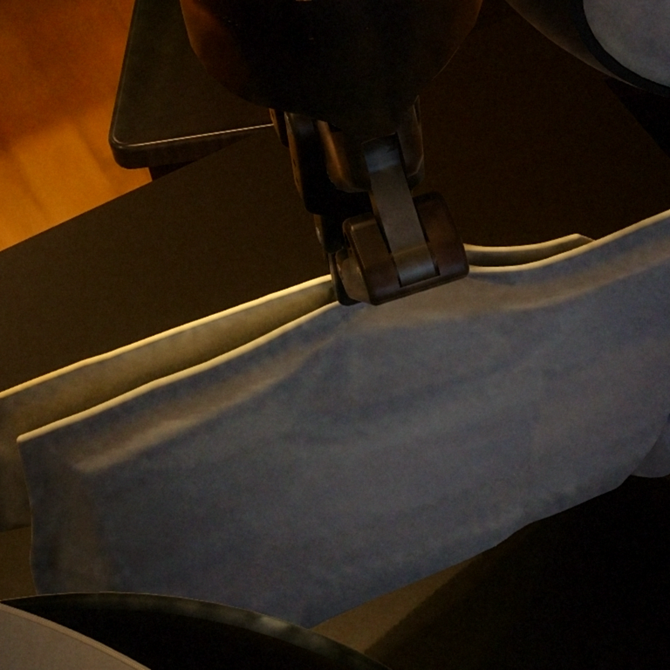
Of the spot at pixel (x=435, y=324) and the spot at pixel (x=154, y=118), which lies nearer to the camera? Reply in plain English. I'd say the spot at pixel (x=435, y=324).
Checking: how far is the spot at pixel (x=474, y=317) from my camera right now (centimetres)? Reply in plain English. Close to 71.2 cm.
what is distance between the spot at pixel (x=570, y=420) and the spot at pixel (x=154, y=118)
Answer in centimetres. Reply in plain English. Approximately 75.3 cm.
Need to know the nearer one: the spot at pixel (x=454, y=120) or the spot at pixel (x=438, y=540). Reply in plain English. Going with the spot at pixel (x=438, y=540).
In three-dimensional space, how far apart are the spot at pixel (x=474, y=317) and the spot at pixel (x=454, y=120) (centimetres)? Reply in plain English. That's roughly 34.4 cm.
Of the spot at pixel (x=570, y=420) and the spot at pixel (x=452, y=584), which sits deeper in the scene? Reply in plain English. The spot at pixel (x=452, y=584) is deeper.
